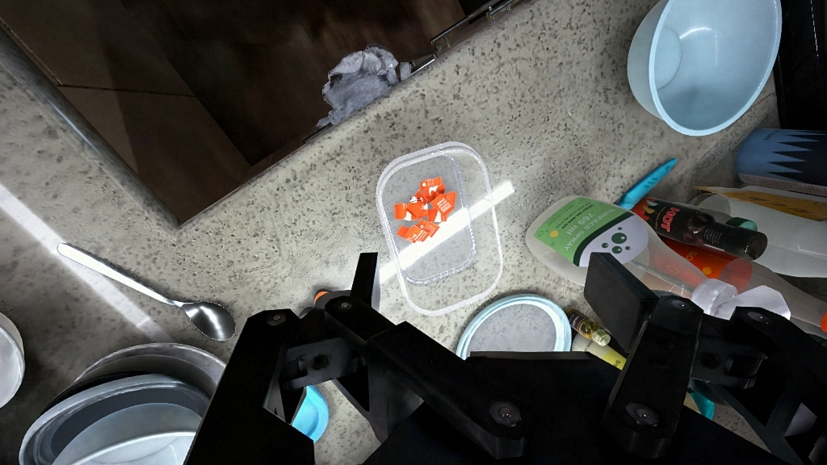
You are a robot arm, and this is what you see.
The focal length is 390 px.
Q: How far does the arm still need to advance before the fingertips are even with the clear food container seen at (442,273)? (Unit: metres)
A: 0.297
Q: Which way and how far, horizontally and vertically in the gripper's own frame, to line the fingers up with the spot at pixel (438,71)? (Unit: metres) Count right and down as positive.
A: 0.006, -0.077
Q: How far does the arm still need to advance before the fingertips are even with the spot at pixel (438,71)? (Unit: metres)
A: 0.318
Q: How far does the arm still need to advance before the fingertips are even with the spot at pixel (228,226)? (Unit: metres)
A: 0.244
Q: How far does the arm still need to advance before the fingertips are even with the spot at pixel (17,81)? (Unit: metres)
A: 0.217
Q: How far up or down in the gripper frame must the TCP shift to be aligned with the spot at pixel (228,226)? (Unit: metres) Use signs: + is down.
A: 0.080
